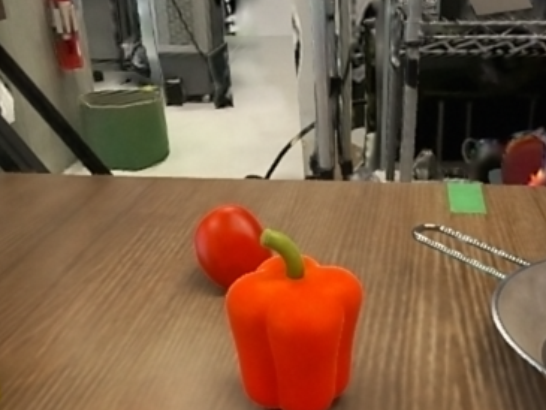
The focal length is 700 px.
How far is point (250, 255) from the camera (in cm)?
35.9
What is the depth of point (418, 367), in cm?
30.3
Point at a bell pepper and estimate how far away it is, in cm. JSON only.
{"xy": [280, 365], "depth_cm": 25.4}
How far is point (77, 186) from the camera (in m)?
0.532
